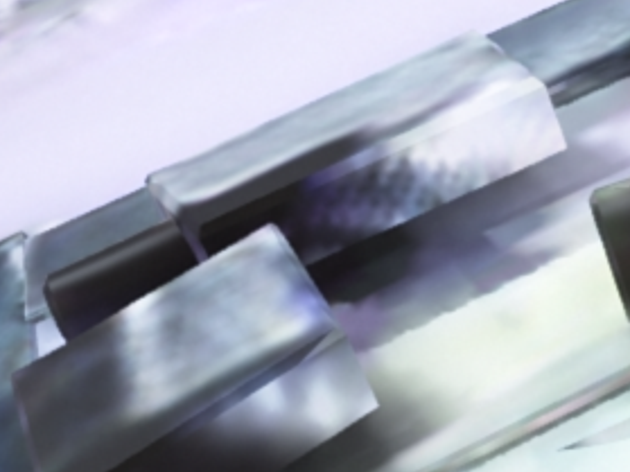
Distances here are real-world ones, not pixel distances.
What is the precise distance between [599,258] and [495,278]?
12mm

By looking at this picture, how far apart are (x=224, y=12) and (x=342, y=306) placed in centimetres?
10.7

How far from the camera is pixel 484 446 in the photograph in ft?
0.591

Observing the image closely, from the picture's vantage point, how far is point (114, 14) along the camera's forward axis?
32.6 centimetres

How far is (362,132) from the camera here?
0.672 feet

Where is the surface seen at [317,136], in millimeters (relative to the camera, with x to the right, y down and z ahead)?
(0, -12, 208)

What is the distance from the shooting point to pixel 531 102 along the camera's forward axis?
202 millimetres

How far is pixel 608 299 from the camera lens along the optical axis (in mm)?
193

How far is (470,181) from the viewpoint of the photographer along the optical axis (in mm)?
204

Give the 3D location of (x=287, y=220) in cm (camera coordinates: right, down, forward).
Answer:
(-0.3, -0.2, 20.0)

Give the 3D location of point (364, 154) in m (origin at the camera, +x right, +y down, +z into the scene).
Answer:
(0.006, -0.009, 0.200)

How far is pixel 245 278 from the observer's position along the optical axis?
0.625ft

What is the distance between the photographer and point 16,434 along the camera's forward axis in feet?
0.684

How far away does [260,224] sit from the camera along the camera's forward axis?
200mm
